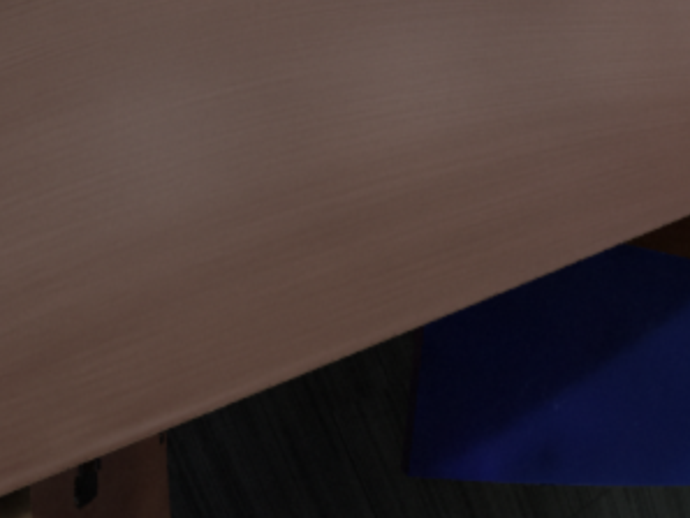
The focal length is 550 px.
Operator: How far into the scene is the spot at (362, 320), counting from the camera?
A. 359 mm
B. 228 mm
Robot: B
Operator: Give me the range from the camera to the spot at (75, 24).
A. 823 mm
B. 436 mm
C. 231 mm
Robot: C
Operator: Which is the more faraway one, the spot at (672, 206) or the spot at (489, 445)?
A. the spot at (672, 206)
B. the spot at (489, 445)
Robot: B
